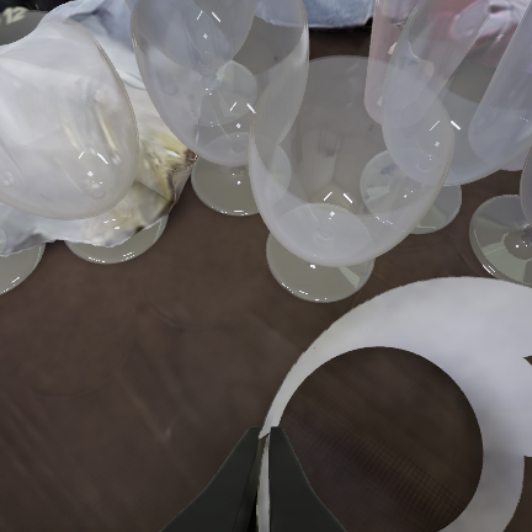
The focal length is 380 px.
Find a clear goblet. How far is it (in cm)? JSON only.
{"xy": [386, 132], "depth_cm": 17.6}
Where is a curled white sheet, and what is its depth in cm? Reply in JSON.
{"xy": [487, 344], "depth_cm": 13.4}
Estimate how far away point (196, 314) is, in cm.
21.7
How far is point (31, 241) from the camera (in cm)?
22.6
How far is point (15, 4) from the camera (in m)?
0.275
